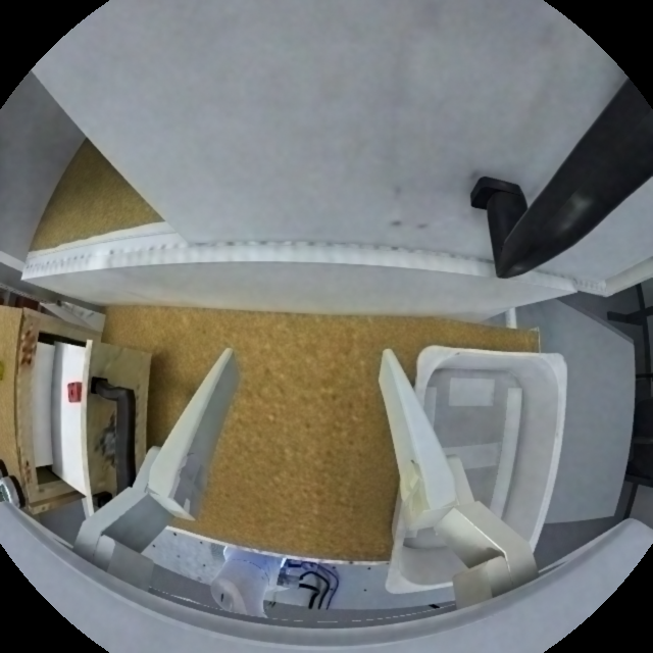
Looking through the camera, the surface at (379, 160) is about 13.5cm away.
In this image, the depth of the surface at (260, 242) is roughly 24.6cm.
Between the surface at (437, 359) and the surface at (366, 488), the greater distance from the camera belongs to the surface at (366, 488).
